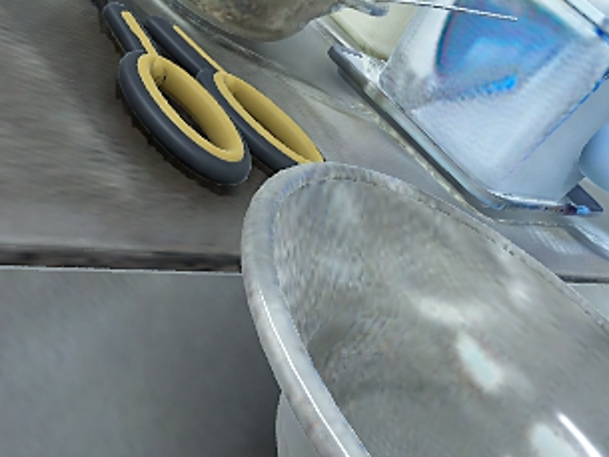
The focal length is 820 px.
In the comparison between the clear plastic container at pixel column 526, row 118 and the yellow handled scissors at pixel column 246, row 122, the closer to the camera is the yellow handled scissors.
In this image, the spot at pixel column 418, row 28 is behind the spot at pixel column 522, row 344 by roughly 9.0 inches.
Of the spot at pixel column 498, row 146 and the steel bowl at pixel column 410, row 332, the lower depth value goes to the steel bowl at pixel column 410, row 332.
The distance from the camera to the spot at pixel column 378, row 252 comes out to 7.0 inches.
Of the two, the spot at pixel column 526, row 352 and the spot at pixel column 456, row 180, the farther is the spot at pixel column 456, row 180.
